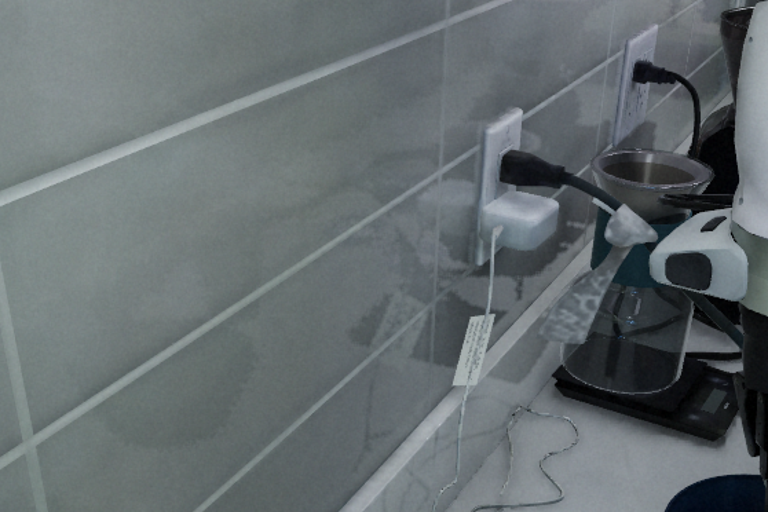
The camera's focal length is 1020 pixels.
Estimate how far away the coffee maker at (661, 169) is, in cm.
93.4
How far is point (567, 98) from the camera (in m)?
0.956
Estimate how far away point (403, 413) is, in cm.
78.7
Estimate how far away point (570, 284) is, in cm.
107.8
